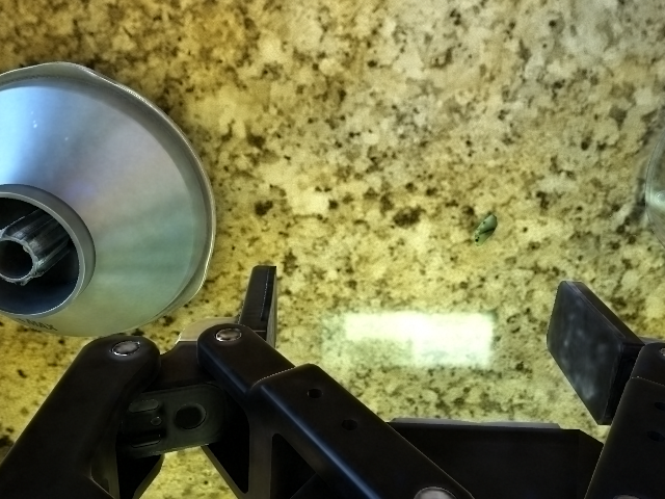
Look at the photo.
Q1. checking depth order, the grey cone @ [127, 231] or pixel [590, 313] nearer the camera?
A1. Should be pixel [590, 313].

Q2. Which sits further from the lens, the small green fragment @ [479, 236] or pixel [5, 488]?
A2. The small green fragment @ [479, 236].

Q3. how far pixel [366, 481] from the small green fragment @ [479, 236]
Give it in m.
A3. 0.260 meters or so.

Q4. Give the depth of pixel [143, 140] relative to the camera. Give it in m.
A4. Pixel [143, 140] sits about 0.259 meters away.

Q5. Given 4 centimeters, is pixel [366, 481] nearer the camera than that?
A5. Nope.

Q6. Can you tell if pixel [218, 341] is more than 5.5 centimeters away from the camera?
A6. Yep.

